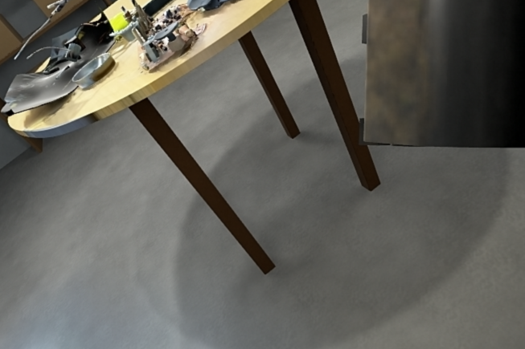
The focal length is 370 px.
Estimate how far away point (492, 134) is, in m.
0.03
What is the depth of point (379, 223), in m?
1.12
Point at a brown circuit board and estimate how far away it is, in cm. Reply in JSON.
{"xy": [170, 39], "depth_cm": 59.6}
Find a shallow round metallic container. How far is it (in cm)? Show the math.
Position in the image: (87, 79)
Opposite edges: (76, 84), (112, 57)
Span in the image = √((112 - 76)² + (84 - 57)²) = 45 px
True span ≈ 8.8 cm
Distance = focal length · true span / span in the image = 370 · 8.8 / 45 = 72.4 cm
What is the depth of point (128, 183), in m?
2.04
